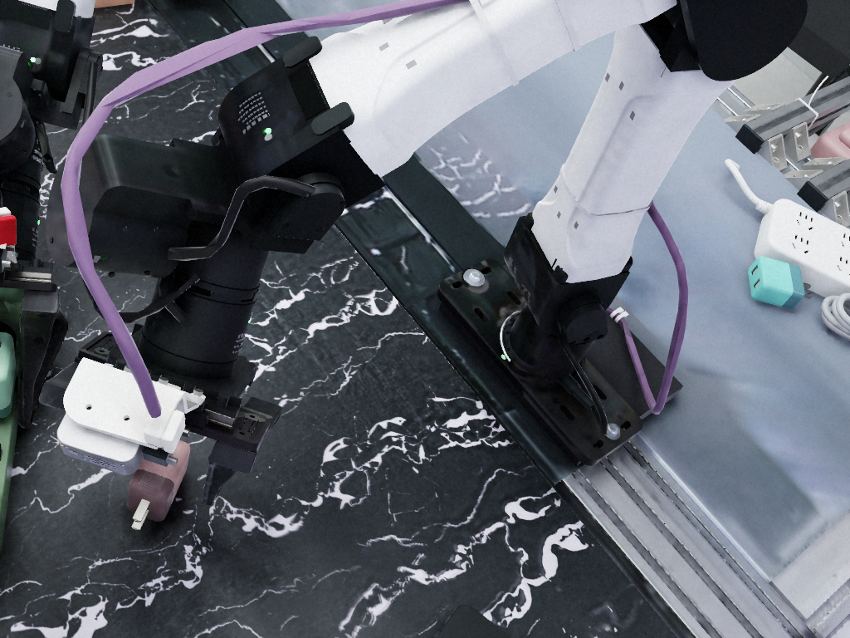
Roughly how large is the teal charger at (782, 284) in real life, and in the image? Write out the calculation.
True size ≈ 5.4 cm
Edges: (748, 275), (804, 290)
Size in pixels = √((804 - 748)² + (290 - 275)²) = 58 px
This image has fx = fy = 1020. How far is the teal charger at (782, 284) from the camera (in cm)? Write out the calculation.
Distance = focal length × true size / size in pixels = 1020 × 5.4 / 58 = 95.0 cm
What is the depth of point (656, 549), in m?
0.803
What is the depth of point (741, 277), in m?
1.019
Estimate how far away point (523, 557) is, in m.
0.762
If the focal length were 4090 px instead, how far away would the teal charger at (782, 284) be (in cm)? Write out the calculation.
Distance = focal length × true size / size in pixels = 4090 × 5.4 / 58 = 380.8 cm
